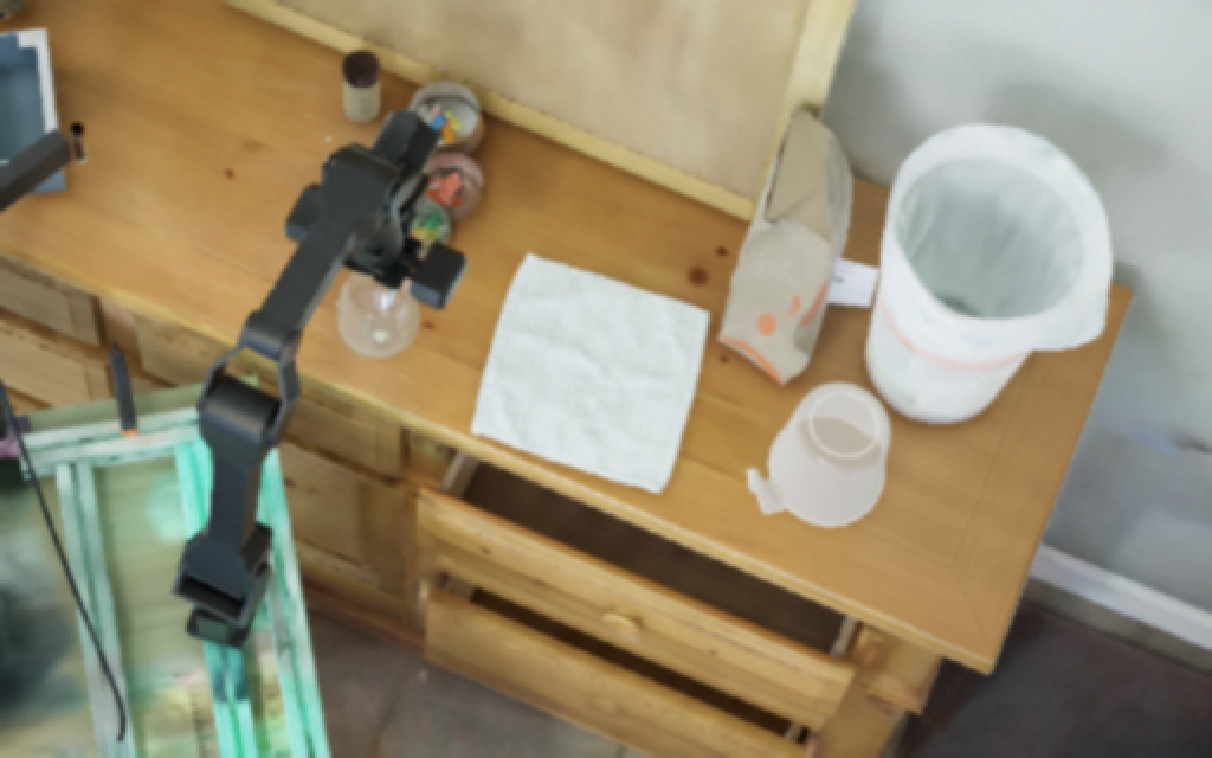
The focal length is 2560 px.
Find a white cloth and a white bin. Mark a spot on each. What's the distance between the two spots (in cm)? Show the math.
White cloth: pixel (614, 394), depth ≈ 282.7 cm
White bin: pixel (983, 238), depth ≈ 278.0 cm
Offset in the image plane ≈ 43.5 cm
Depth offset = 282.7 - 278.0 = 4.7 cm
Distance = √(offset in the image plane² + depth offset²) = √(43.5² + 4.7²) = 43.8 cm
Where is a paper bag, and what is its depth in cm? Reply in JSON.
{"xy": [798, 247], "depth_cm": 265.6}
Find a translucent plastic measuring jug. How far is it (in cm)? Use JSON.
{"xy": [836, 448], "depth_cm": 269.2}
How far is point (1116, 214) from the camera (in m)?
2.893
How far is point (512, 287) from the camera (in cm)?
287.5
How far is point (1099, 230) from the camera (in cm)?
260.5
